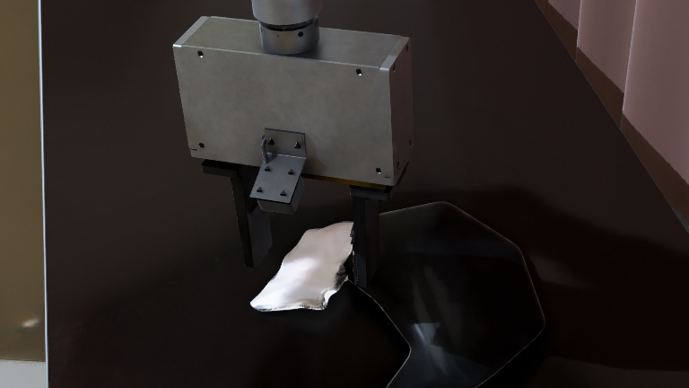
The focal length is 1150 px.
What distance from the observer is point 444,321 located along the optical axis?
0.79 m

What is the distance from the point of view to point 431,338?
0.79m

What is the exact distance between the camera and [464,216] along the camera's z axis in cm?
89.0

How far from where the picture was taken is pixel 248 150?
740mm

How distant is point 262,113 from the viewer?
72.0 centimetres

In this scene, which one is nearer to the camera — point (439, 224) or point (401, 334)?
point (401, 334)

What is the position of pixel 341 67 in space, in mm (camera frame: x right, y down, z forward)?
(-2, -75, 681)

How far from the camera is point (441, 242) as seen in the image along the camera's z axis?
858mm

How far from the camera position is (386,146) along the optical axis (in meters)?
0.70

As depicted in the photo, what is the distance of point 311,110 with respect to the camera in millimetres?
706

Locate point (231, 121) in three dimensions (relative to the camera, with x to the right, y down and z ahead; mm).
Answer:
(-72, -46, 732)

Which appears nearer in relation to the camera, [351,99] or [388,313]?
[351,99]

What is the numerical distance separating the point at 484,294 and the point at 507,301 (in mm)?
17

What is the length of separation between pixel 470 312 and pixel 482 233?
0.09 meters

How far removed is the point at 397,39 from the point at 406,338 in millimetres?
219

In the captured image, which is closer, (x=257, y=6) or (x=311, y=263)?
(x=257, y=6)

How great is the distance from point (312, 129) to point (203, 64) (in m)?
0.08
